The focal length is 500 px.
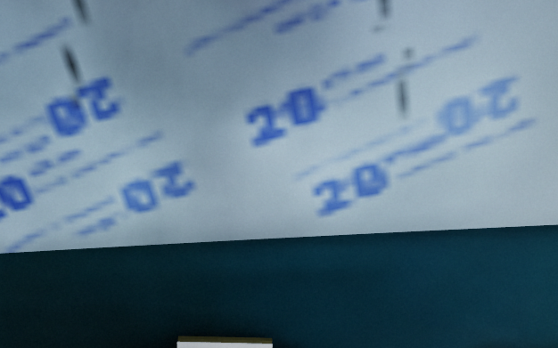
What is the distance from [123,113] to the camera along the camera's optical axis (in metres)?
0.085

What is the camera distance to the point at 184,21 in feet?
0.262

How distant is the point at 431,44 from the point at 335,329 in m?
0.063

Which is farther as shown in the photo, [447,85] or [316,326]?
[316,326]

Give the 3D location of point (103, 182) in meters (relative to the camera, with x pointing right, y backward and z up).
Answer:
(-0.032, -0.089, -0.002)

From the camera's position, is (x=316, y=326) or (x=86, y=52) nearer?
(x=86, y=52)

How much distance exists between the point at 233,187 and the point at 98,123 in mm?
26

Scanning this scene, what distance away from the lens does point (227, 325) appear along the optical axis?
0.109 m

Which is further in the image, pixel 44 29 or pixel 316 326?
pixel 316 326

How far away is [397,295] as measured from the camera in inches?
4.24

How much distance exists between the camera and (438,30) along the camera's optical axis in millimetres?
82

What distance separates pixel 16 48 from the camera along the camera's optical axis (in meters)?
0.080

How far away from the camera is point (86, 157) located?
0.087 meters

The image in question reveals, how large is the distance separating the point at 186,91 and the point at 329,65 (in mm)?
24

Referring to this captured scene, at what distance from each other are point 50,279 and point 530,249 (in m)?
0.101

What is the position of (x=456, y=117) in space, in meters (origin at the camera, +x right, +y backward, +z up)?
(0.030, -0.087, 0.010)

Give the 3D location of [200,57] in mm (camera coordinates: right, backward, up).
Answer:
(-13, -82, 19)

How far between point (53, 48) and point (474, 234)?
87 mm

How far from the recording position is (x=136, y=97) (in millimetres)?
84

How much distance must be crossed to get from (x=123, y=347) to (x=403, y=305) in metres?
0.063

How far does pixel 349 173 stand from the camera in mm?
90
